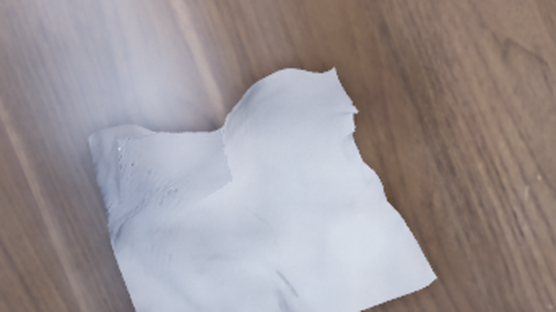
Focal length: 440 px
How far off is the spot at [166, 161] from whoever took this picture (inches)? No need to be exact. 9 inches
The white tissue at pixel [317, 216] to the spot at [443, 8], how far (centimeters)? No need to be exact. 13 centimeters
